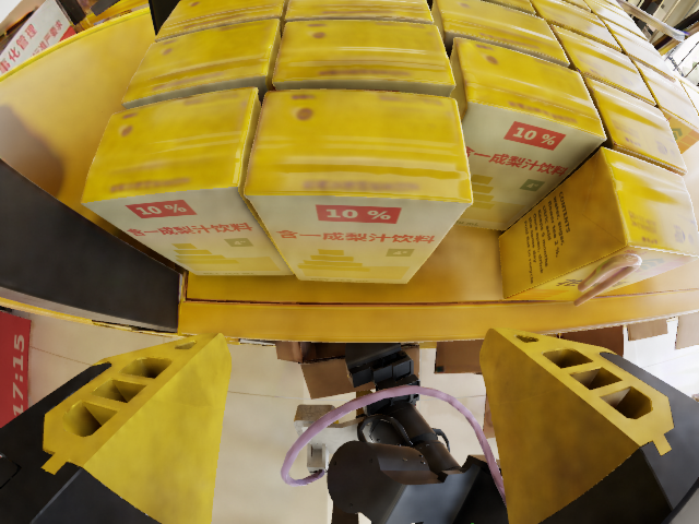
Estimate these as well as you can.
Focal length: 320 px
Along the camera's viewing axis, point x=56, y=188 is 204 millimeters out.
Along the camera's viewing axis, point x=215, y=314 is 179 millimeters out.
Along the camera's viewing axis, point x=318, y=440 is 294 millimeters out.
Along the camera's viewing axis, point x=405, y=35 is 103 millimeters out.
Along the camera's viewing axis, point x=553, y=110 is 94 millimeters out.
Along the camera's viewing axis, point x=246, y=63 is 98 millimeters out.
